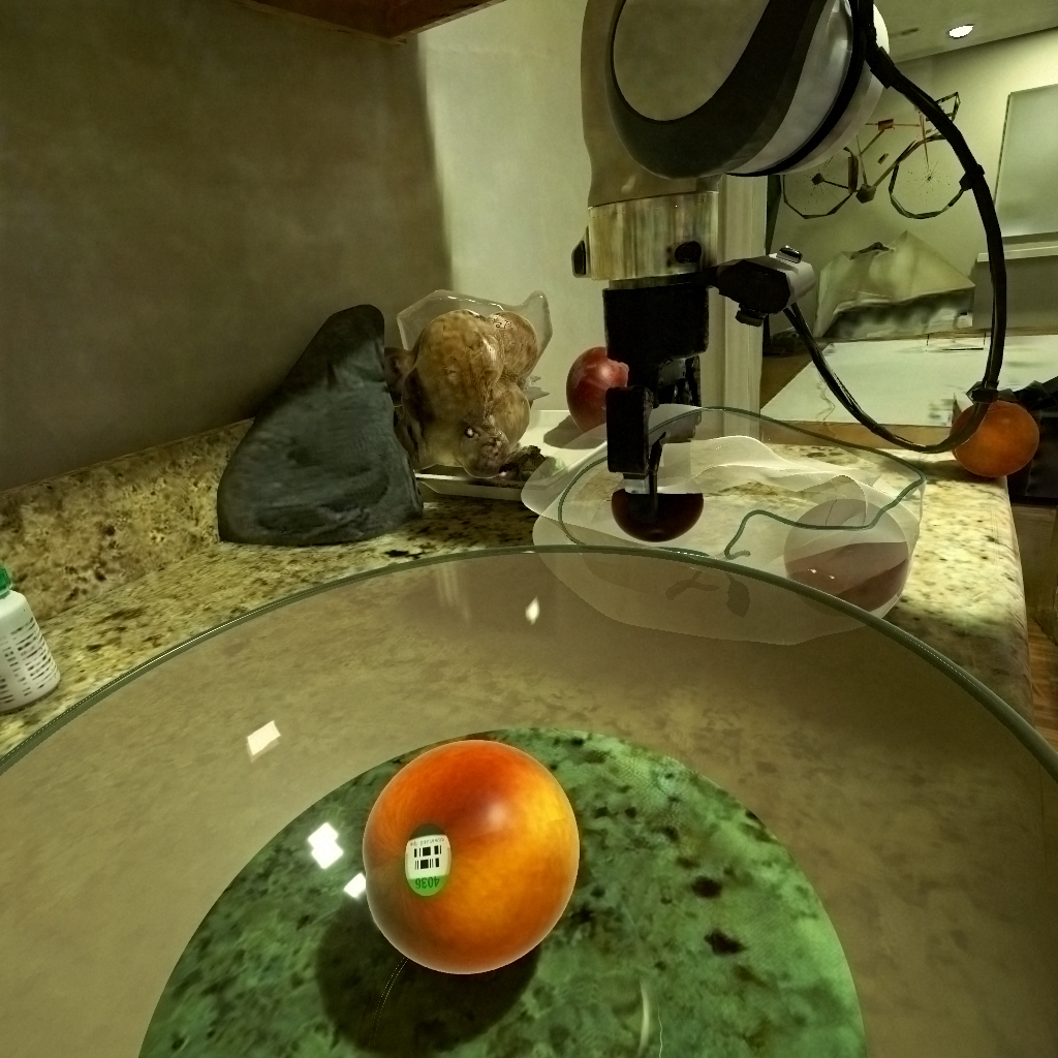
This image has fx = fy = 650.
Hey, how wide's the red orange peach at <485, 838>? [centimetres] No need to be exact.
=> 7
